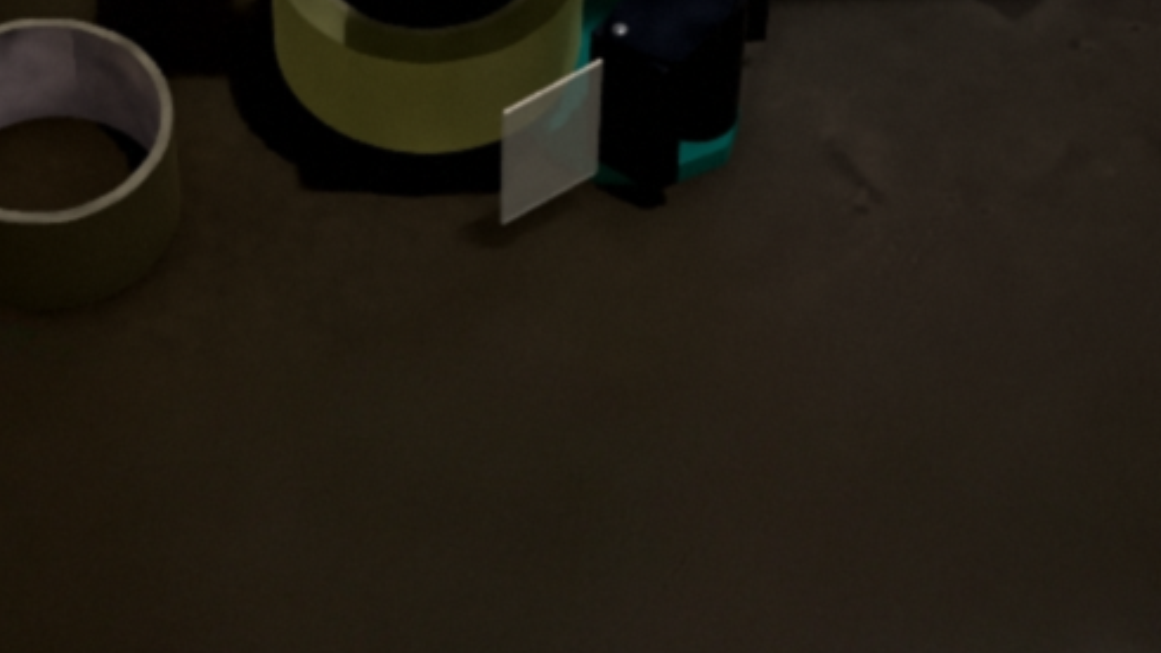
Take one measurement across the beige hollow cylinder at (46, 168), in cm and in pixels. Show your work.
Physical size ≈ 9.6 cm
Endpoints: (28, 19), (64, 307)
Size in pixels = √((64 − 28)² + (307 − 19)²) = 290 px
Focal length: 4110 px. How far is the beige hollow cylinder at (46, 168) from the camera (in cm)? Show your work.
Distance from the camera = focal length × physical size / size in pixels = 4110 × 9.6 / 290 = 136.1 cm
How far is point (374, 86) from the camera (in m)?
1.313
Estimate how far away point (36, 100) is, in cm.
137.0
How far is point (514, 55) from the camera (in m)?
1.309
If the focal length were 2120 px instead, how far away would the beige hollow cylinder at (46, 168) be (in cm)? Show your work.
Distance from the camera = focal length × physical size / size in pixels = 2120 × 9.6 / 290 = 70.2 cm
